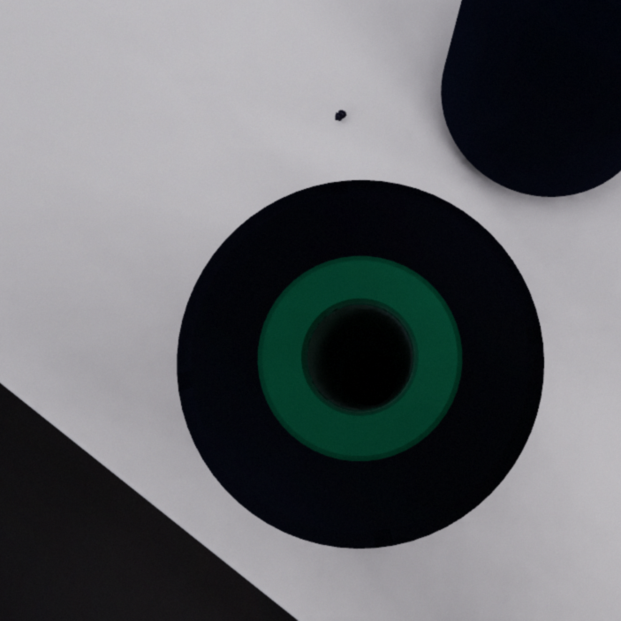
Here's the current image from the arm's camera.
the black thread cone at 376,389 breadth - 0.053 m
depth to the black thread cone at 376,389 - 0.230 m
